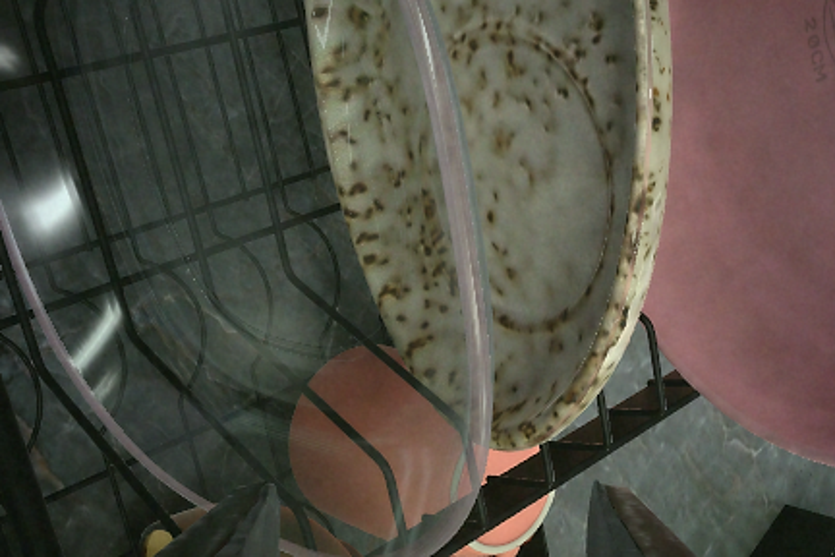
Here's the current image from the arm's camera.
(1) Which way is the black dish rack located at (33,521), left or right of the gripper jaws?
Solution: left
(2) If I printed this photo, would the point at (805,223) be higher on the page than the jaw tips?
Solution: yes
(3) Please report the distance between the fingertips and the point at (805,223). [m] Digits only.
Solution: 0.164
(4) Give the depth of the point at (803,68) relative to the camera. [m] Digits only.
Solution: 0.266
